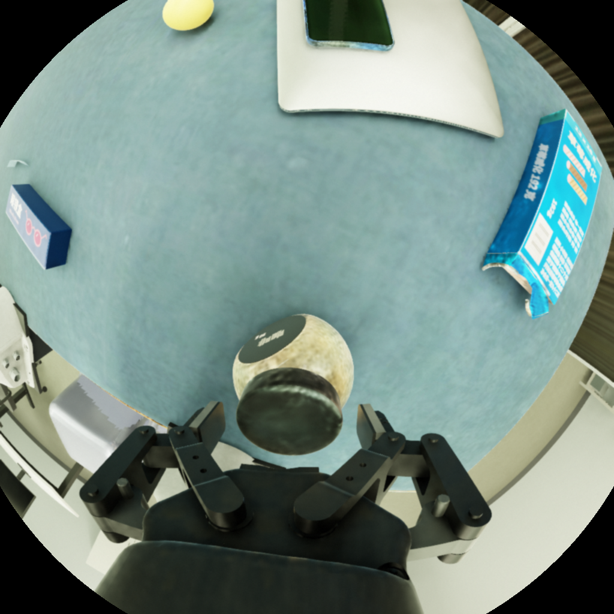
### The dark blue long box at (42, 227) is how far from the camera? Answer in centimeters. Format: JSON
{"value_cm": 14.2}

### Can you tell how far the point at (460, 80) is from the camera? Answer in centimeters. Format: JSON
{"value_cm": 12.2}

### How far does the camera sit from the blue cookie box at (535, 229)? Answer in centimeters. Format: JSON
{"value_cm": 14.1}

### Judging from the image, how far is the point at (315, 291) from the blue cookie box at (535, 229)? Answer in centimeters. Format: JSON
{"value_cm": 21.2}

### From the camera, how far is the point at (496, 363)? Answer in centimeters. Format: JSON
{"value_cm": 23.5}

